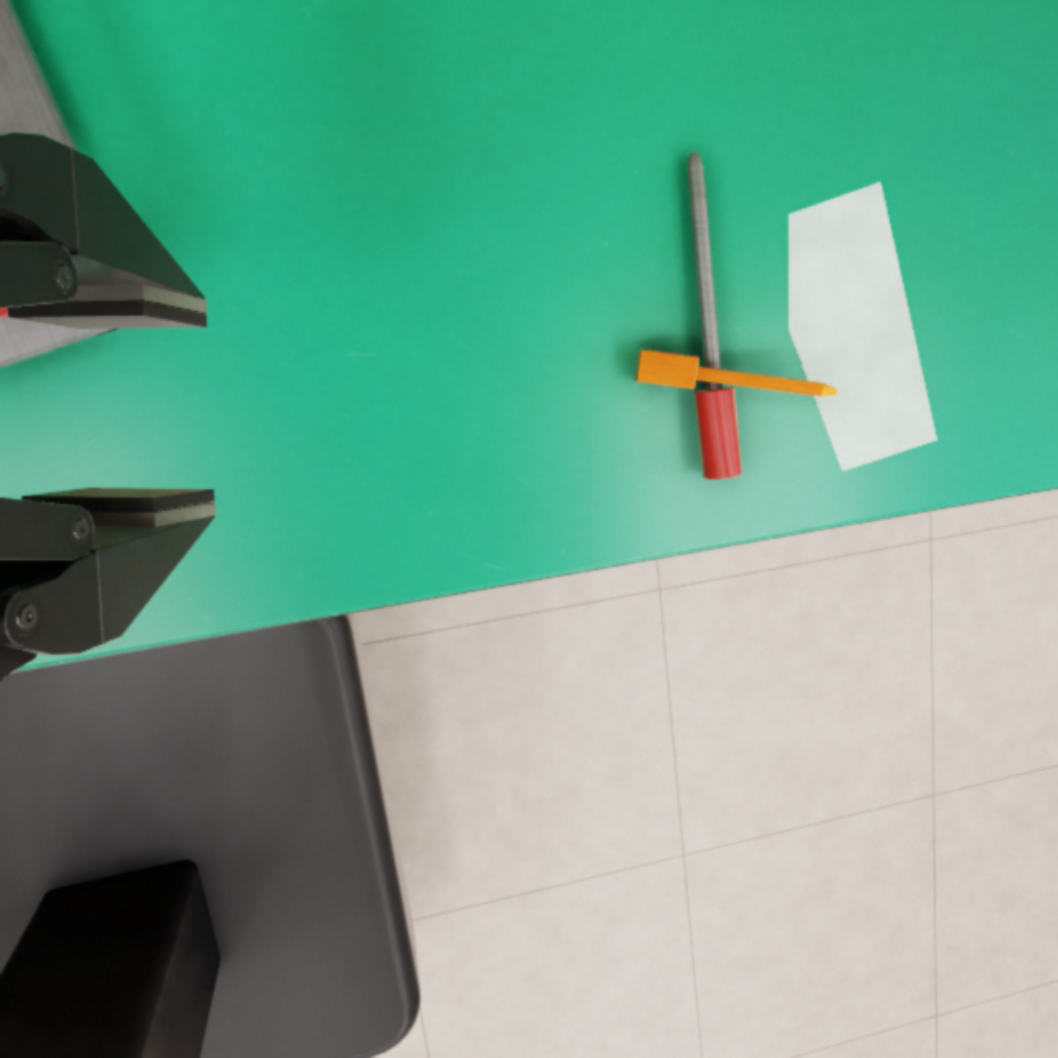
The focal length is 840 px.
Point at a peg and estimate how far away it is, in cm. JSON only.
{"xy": [681, 374], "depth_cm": 31.1}
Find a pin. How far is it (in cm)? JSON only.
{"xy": [713, 400], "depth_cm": 31.7}
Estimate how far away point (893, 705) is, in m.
1.368
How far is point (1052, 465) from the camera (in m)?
0.369
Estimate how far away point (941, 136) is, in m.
0.328
